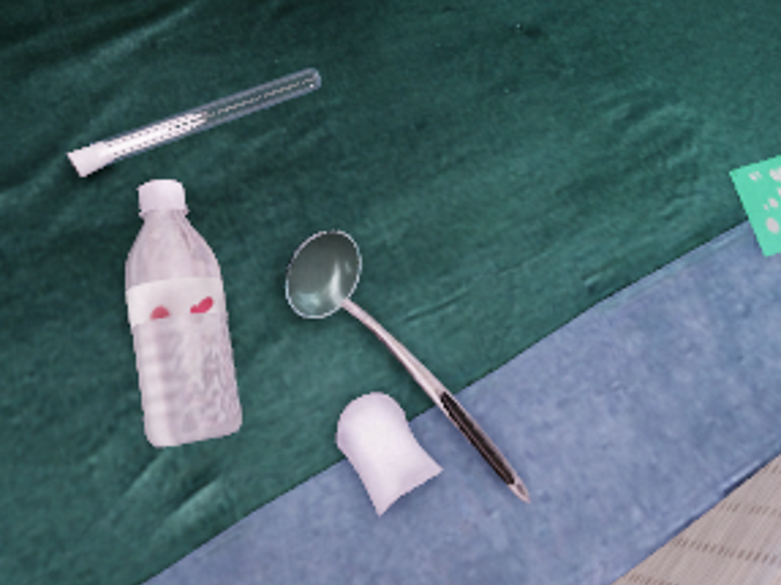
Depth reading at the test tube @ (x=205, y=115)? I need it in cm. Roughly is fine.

62

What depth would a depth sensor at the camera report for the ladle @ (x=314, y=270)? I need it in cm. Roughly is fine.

63

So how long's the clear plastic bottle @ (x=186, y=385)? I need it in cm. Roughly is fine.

17

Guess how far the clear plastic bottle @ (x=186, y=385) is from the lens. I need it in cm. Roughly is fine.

54

